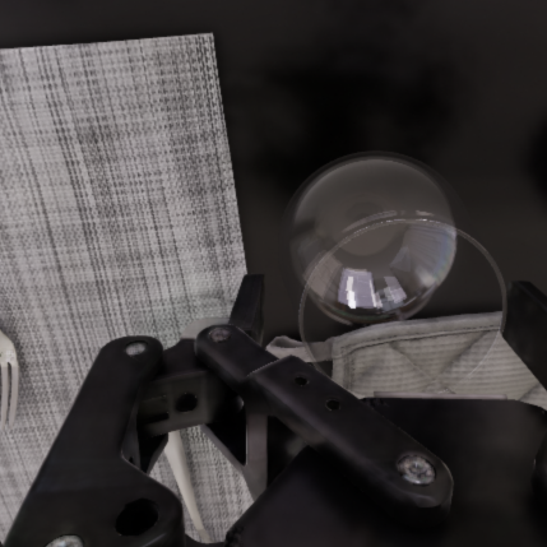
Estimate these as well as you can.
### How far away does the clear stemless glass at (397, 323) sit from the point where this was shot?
The depth is 22.5 centimetres.

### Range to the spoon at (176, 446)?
Maybe 30.3 centimetres.

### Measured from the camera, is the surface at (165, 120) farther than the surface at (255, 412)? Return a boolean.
True

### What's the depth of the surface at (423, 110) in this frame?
Roughly 21.9 centimetres.

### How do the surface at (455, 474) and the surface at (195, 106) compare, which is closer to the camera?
the surface at (455, 474)

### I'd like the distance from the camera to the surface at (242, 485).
About 32.2 centimetres from the camera.

